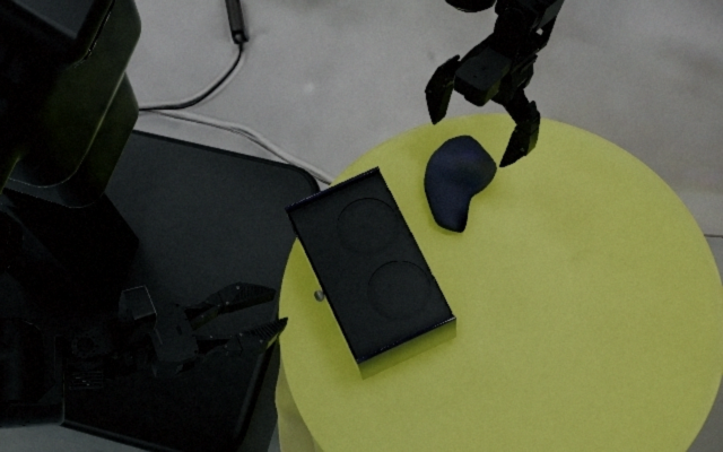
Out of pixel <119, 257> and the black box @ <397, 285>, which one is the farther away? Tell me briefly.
From the camera's viewpoint, the farther of pixel <119, 257> and the black box @ <397, 285> is pixel <119, 257>.

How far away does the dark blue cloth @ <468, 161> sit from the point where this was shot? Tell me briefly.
In this image, the depth of the dark blue cloth @ <468, 161> is roughly 1.53 meters.

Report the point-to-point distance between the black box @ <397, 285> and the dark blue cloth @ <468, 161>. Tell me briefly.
distance from the black box @ <397, 285> to the dark blue cloth @ <468, 161> is roughly 0.21 meters

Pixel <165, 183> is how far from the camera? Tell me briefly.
The range from the camera to pixel <165, 183> is 2.06 meters.

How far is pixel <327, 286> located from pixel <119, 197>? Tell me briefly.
The direct distance between pixel <327, 286> and pixel <119, 197> works out to 0.73 meters.

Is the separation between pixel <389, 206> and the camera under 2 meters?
Yes

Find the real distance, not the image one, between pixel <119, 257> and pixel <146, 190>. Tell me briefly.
The vector from pixel <119, 257> to pixel <146, 190> has a length of 0.17 meters.

